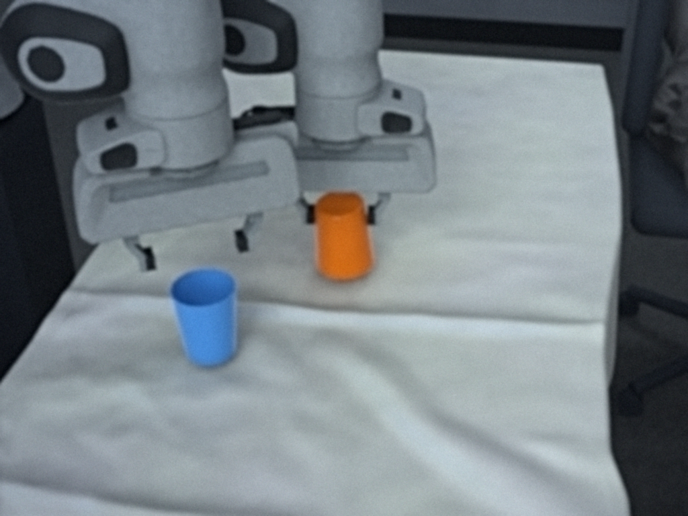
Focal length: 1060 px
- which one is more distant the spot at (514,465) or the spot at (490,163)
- the spot at (490,163)
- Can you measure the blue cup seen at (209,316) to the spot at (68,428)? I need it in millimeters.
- roughly 166 mm
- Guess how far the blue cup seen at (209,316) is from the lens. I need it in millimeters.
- roughly 1005 mm
